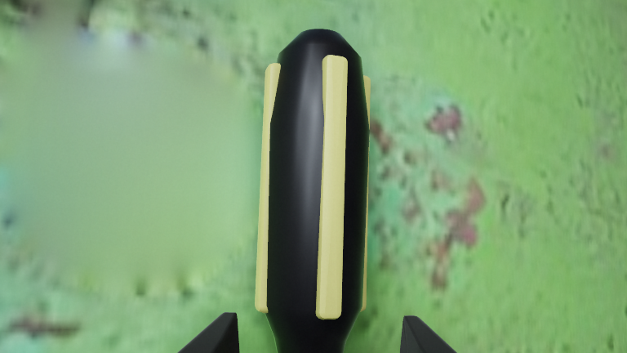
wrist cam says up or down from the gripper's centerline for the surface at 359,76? up
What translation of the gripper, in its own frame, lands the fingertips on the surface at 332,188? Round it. 0 inches right, then 1 inch up, then 1 inch forward
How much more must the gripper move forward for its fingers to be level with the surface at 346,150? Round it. 1 inch
